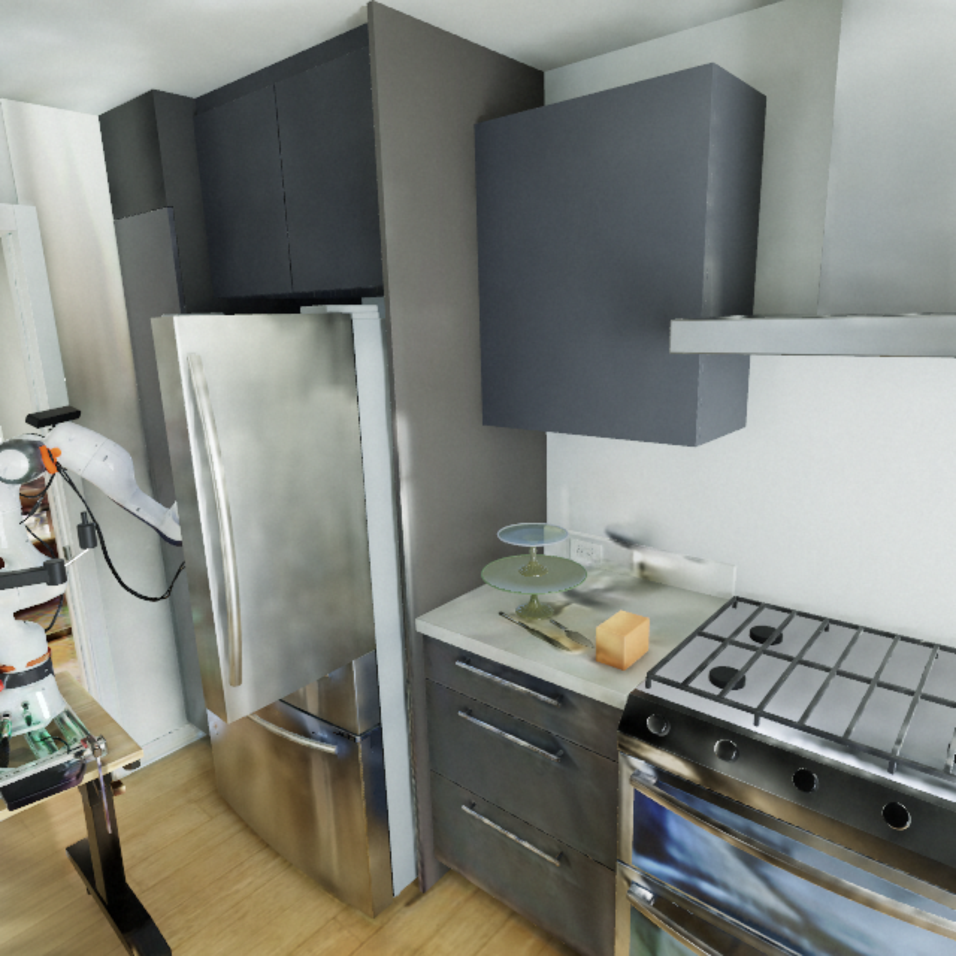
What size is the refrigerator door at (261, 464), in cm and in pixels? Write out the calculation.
Actual size ~ 86.9 cm
Endpoints: (250, 315), (280, 697)
Size in pixels = sqrt((280 - 250)**2 + (697 - 315)**2) = 383 px
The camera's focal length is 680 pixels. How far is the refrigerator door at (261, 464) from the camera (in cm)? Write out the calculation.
Distance from the camera = focal length * actual size / size in pixels = 680 * 86.9 / 383 = 154.3 cm
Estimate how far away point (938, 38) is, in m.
1.22
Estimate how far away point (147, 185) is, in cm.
223.1
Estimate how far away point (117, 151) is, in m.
2.31
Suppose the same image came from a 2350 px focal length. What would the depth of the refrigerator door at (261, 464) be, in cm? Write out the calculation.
Distance from the camera = focal length * actual size / size in pixels = 2350 * 86.9 / 383 = 533.2 cm
